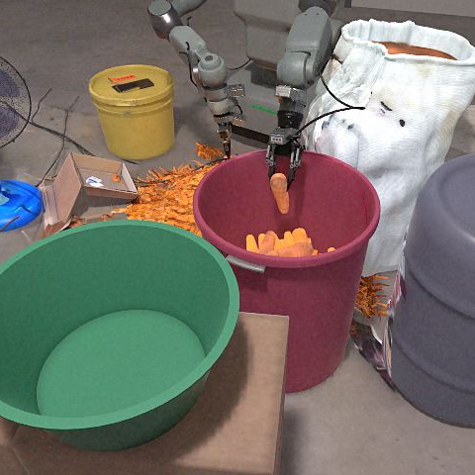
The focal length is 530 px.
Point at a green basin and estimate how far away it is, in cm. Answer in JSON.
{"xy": [72, 305], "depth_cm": 93.9}
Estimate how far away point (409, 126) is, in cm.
140.4
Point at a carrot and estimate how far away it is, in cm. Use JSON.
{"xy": [283, 206], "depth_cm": 139.7}
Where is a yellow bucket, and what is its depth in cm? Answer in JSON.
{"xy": [126, 123], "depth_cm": 217.9}
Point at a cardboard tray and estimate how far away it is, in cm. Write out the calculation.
Location: (63, 185)
Edge pixels: (42, 201), (125, 165)
Size in pixels = √((125 - 42)² + (201 - 165)²) = 90 px
True size ≈ 35.2 cm
Depth = focal length × true size / size in pixels = 530 × 35.2 / 90 = 207.3 cm
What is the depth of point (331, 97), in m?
1.48
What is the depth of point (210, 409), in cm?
84.6
